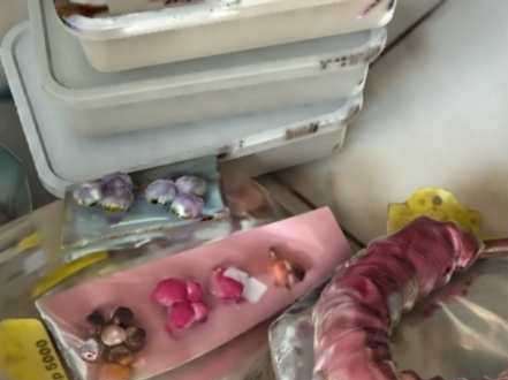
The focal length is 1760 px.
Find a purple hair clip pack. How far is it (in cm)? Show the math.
Position in the image: (135, 192)
Endpoints: (62, 216), (223, 183)
Apparent size = √((223 - 62)² + (216 - 183)²) = 164 px
True size ≈ 8.4 cm
Distance from the camera = focal length · true size / apparent size = 1760 · 8.4 / 164 = 90.1 cm
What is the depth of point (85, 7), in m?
0.850
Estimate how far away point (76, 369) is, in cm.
82.9
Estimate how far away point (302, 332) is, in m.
0.847
